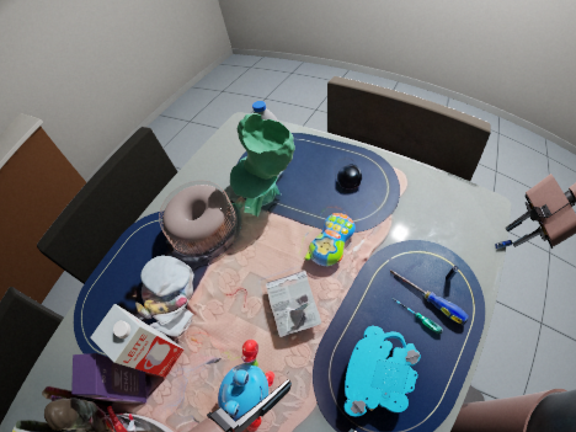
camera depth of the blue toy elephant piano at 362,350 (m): 0.510
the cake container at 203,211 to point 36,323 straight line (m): 0.579
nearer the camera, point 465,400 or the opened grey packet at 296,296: opened grey packet at 296,296
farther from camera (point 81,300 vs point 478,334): point 81,300
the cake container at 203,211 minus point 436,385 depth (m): 0.177
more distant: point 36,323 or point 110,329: point 36,323
